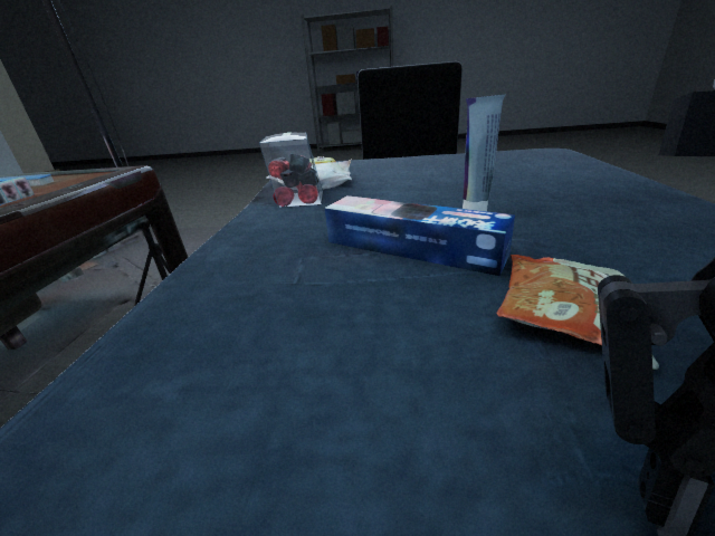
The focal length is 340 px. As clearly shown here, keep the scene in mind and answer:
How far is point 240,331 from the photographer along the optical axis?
29.6cm

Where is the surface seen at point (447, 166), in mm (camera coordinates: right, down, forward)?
(206, -231, 777)

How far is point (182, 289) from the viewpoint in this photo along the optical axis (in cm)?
36.8

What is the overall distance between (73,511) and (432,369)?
21.6cm

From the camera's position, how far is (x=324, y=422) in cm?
20.9

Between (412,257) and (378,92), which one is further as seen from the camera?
(378,92)

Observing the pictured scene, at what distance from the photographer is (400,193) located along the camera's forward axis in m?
0.620

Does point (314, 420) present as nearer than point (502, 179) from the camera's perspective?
Yes

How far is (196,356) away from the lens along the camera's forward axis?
0.271 meters

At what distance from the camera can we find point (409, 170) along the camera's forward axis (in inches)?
30.54

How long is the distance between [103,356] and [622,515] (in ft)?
1.163

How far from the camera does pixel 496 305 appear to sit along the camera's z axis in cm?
30.1

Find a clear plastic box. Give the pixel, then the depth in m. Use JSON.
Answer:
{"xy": [294, 164], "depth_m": 0.567}

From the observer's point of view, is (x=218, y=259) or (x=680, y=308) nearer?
(x=680, y=308)

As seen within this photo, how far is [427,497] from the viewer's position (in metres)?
0.167

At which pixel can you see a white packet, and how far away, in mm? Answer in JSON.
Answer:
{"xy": [327, 178], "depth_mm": 677}

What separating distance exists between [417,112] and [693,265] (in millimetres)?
1326

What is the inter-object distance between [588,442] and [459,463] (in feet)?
0.237

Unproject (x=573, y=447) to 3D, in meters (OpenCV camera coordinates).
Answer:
(0.117, 0.097, 0.184)

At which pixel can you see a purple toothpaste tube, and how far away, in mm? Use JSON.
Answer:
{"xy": [474, 183], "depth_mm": 445}
